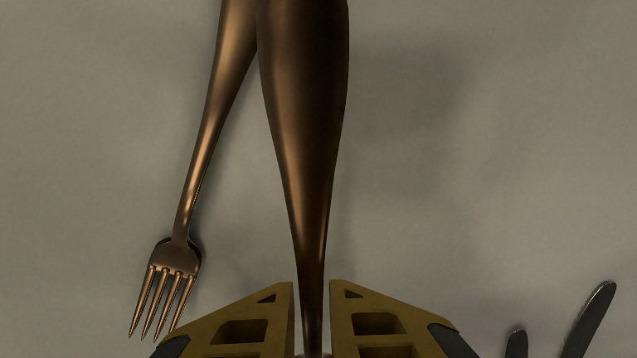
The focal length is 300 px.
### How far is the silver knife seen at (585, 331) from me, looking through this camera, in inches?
around 8.3 in

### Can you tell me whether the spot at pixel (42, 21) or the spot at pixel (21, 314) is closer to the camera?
the spot at pixel (42, 21)

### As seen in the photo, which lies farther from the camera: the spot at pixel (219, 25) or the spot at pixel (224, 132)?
the spot at pixel (224, 132)

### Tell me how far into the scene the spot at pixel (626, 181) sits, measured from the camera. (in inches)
around 5.8 in

